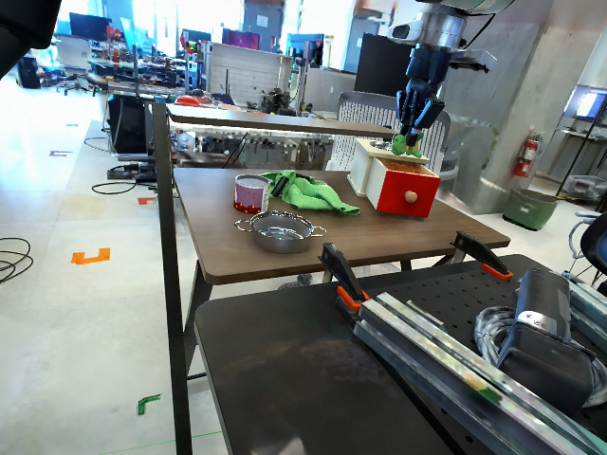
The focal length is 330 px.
Q: Estimate the distance between the camera and the steel pot at <270, 225>. Use centimeters.
A: Roughly 57.0 cm.
Q: How far does the green yellow plush toy at <396, 145> lie from the point of view of this shot? Use centimeters.
A: 68.7 cm.
Q: The wooden drawer box at <406, 191> or pixel <341, 245>, farther from camera?
A: I'd go with the wooden drawer box at <406, 191>.
Q: Give me the range from the camera to pixel <291, 394>. Use centimeters.
A: Depth: 28.3 cm.
